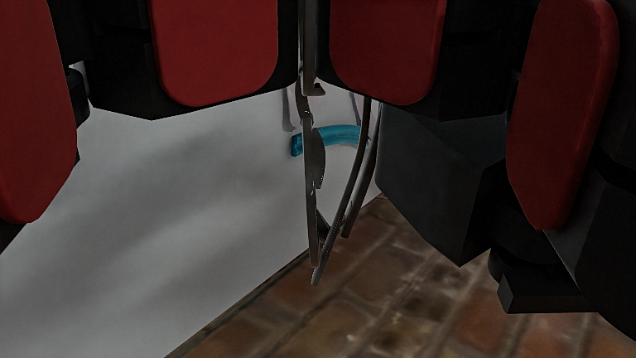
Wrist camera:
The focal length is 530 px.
closer to viewer the point at x=469, y=137 vs the thin frame glasses located at x=306, y=9	The thin frame glasses located at x=306, y=9
the point at x=62, y=193 depth value	31cm
the point at x=416, y=86 z-depth	12cm
point-to-point distance the point at x=416, y=86–the thin frame glasses located at x=306, y=9	4cm
depth reading for the point at x=219, y=287	47cm
greater camera distance (the point at x=134, y=290, the point at x=7, y=107)	The point at x=134, y=290
the point at x=7, y=107 → the point at x=469, y=137 length	12cm
measured depth of the point at x=7, y=107	7cm
